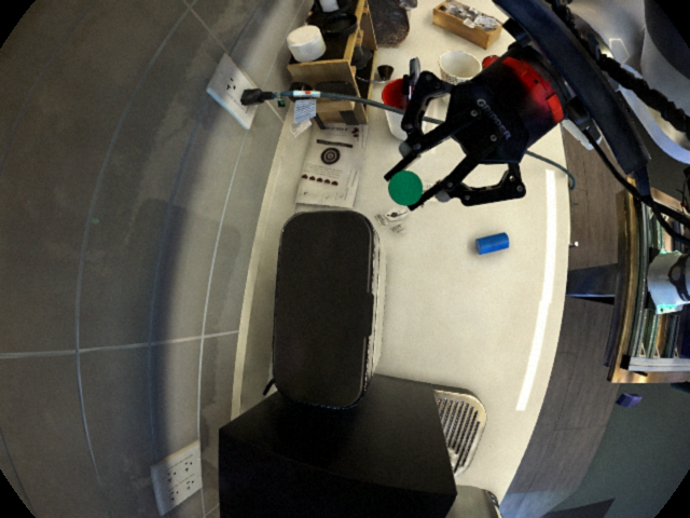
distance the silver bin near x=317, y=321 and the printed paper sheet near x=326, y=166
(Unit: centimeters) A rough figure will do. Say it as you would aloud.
thirty-seven centimetres

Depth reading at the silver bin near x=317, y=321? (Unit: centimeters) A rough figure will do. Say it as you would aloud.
thirty-two centimetres

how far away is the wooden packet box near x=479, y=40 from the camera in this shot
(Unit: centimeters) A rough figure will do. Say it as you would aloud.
fifty-one centimetres

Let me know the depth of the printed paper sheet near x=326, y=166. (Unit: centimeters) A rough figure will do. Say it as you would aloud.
fifty-seven centimetres

